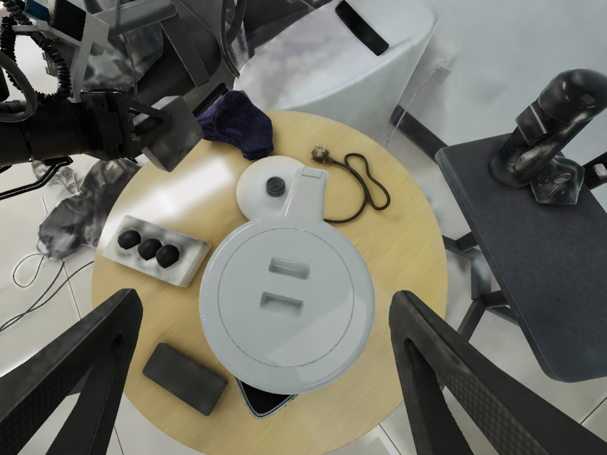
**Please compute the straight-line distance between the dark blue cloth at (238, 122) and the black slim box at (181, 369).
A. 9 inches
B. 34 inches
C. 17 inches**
C. 17 inches

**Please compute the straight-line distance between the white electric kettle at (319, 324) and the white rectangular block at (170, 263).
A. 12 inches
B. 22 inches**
A. 12 inches

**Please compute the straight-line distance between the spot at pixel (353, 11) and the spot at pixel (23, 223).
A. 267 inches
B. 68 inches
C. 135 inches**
B. 68 inches

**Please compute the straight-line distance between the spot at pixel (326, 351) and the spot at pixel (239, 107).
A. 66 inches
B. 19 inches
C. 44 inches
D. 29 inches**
B. 19 inches

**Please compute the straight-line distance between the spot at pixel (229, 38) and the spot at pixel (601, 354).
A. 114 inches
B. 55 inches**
B. 55 inches

